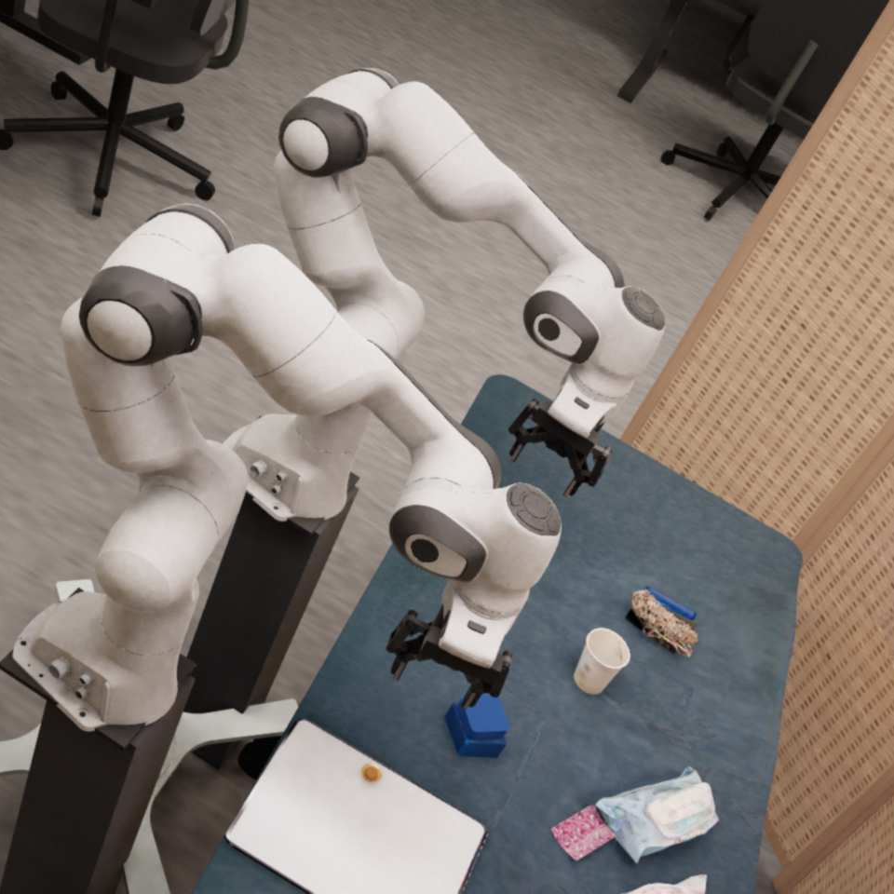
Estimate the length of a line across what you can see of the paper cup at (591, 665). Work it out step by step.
Physical size ≈ 10.2 cm
Opposite edges: (575, 683), (619, 636)
Size in pixels = sqrt((619 - 575)^2 + (683 - 636)^2) = 64 px
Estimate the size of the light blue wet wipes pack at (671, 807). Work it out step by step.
Physical size ≈ 16.3 cm
Opposite edges: (613, 833), (711, 790)
Size in pixels = sqrt((711 - 613)^2 + (833 - 790)^2) = 107 px
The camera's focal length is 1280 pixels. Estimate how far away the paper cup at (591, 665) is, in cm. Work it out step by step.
Distance = focal length * physical size / size in pixels = 1280 * 10.2 / 64 = 204.0 cm
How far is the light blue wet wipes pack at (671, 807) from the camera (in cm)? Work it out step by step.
Distance = focal length * physical size / size in pixels = 1280 * 16.3 / 107 = 195.0 cm
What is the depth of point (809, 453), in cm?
266.5
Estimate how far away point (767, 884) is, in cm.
277.1
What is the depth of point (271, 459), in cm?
202.3
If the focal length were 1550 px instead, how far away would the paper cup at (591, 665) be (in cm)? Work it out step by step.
Distance = focal length * physical size / size in pixels = 1550 * 10.2 / 64 = 247.0 cm
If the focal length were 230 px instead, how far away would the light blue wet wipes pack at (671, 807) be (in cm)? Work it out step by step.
Distance = focal length * physical size / size in pixels = 230 * 16.3 / 107 = 35.0 cm
